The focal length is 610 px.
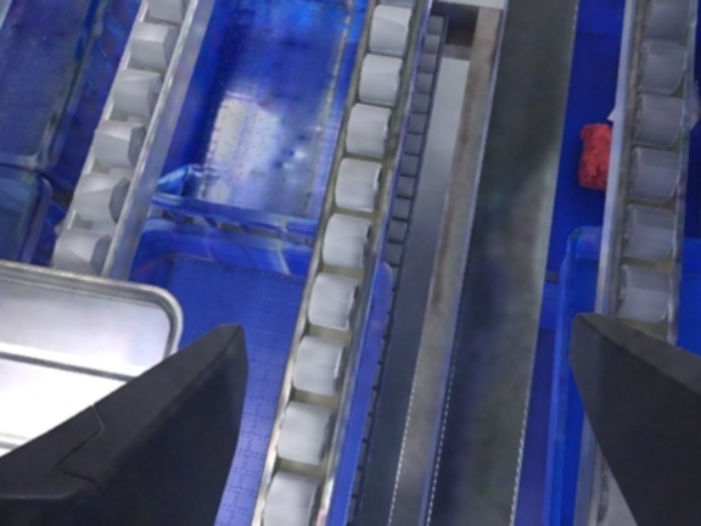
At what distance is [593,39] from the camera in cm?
99.8

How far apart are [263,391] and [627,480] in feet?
2.703

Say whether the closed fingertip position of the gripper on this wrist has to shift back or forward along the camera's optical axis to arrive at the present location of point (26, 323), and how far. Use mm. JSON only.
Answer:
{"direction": "forward", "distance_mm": 237}

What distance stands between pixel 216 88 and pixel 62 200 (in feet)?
1.803

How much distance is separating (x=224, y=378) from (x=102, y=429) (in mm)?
26

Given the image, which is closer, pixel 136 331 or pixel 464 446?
pixel 464 446

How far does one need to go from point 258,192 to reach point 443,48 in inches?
16.30

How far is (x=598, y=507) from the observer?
313 mm

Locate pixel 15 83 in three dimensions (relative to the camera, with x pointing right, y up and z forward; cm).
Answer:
(-57.6, 30.8, 105.2)

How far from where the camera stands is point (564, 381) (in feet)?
1.958

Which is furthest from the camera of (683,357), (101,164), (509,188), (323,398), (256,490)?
(256,490)

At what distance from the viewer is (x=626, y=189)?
1.183 feet

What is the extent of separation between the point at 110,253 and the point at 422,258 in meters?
0.940

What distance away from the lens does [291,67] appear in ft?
3.357

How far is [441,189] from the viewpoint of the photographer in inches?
52.55

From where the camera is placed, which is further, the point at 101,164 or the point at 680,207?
the point at 101,164

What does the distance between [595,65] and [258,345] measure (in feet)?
2.302

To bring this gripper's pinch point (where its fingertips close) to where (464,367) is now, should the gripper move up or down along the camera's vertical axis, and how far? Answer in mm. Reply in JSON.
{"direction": "down", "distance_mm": 38}

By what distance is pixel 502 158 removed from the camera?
0.340 meters

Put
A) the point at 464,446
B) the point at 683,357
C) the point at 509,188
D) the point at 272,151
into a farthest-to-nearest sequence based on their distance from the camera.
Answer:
1. the point at 272,151
2. the point at 509,188
3. the point at 464,446
4. the point at 683,357

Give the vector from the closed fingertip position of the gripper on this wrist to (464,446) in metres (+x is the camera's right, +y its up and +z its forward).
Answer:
(0.045, -0.075, 0.186)

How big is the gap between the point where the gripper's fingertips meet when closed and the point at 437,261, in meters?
0.793

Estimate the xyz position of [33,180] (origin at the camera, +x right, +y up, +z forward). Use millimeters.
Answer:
(-435, 113, 841)

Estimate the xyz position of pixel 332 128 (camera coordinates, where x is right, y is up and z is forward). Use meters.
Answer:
(-0.028, 0.219, 0.987)

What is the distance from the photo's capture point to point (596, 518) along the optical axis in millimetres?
311

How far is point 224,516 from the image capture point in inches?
33.10

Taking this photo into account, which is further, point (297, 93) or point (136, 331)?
point (297, 93)
